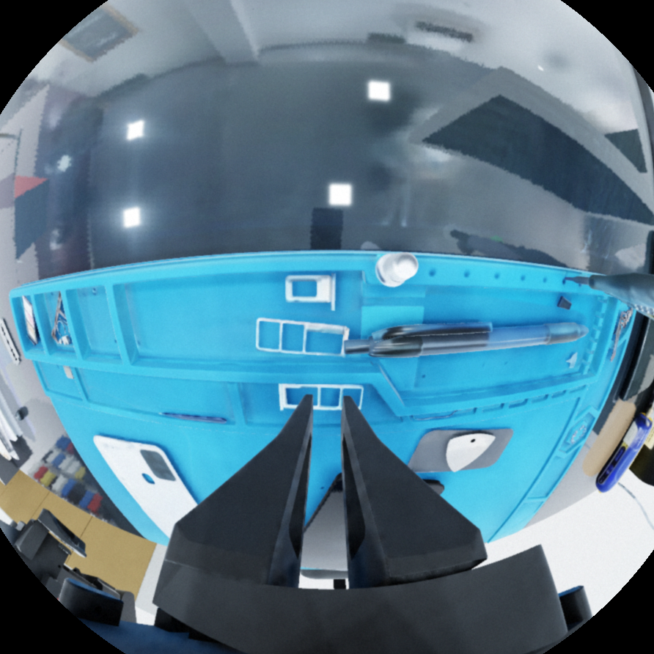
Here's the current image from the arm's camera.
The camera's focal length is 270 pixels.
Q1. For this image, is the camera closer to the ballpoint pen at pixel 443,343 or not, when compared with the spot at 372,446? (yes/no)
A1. no

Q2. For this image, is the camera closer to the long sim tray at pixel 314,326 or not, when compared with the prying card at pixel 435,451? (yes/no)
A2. yes

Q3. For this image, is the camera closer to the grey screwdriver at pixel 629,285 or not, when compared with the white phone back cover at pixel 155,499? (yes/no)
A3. yes

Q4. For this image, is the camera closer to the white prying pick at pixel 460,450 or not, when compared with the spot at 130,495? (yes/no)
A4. yes

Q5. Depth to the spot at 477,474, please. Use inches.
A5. 5.9 in

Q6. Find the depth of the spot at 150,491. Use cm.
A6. 15.4 cm

